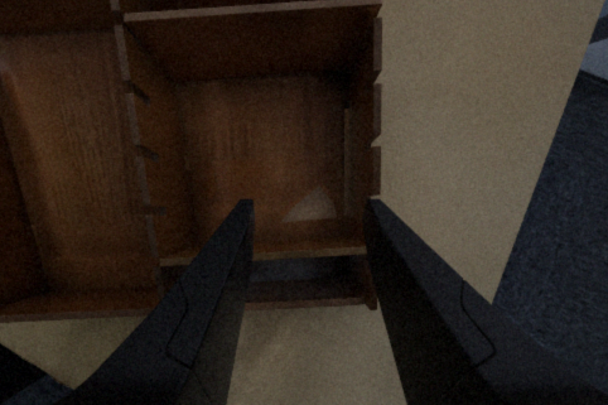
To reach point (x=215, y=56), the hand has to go left.
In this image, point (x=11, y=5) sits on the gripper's left.
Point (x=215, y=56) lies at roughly 13.4 centimeters from the camera.
